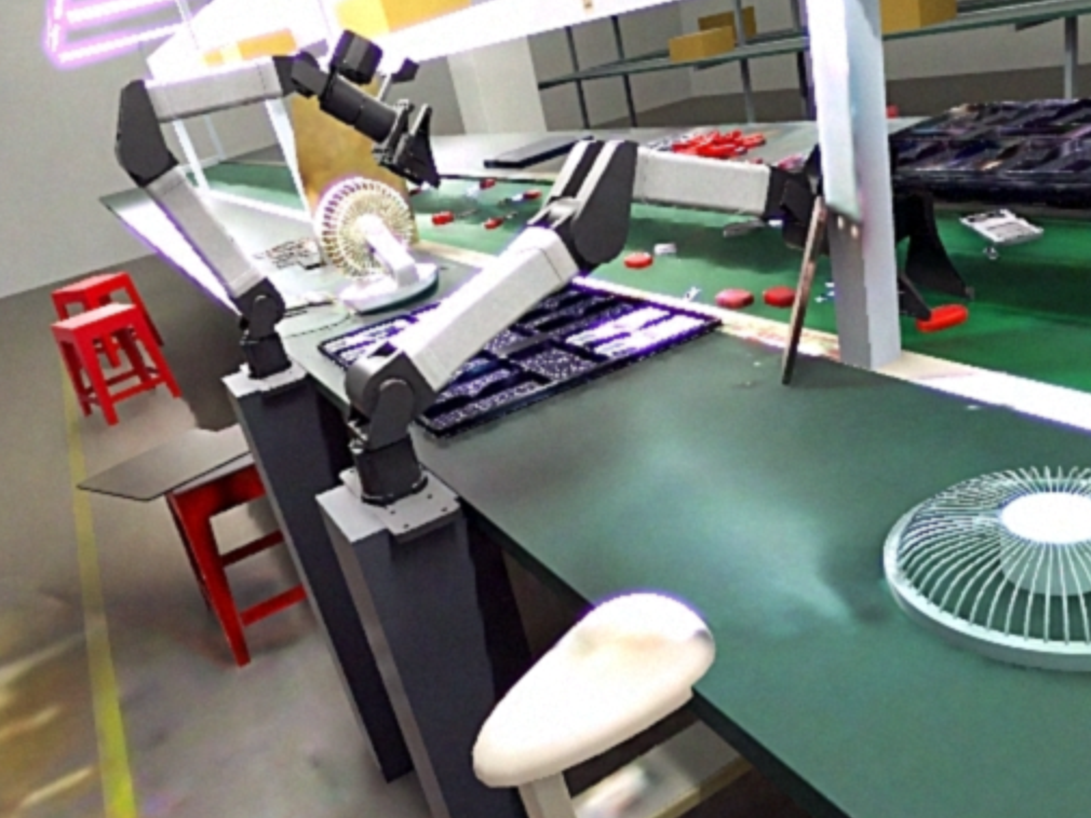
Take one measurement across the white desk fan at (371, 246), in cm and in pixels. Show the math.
Physical size ~ 24.4 cm
Endpoints: (341, 182), (400, 308)
Apparent size = sqrt((400 - 341)**2 + (308 - 182)**2) = 139 px
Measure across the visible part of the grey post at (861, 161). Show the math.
Physical size ~ 6.3 cm
Endpoints: (821, 164), (889, 159)
Apparent size = sqrt((889 - 821)**2 + (164 - 159)**2) = 68 px
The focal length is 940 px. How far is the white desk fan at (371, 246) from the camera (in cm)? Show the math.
Depth = focal length * physical size / apparent size = 940 * 24.4 / 139 = 165.0 cm
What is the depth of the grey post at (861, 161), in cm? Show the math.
Depth = focal length * physical size / apparent size = 940 * 6.3 / 68 = 87.1 cm
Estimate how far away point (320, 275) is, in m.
2.144
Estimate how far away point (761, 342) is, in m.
1.124
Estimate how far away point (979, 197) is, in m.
1.364
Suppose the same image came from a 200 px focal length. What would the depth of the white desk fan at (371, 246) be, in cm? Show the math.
Depth = focal length * physical size / apparent size = 200 * 24.4 / 139 = 35.1 cm
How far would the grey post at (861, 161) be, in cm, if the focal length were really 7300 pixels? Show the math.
Depth = focal length * physical size / apparent size = 7300 * 6.3 / 68 = 676.3 cm
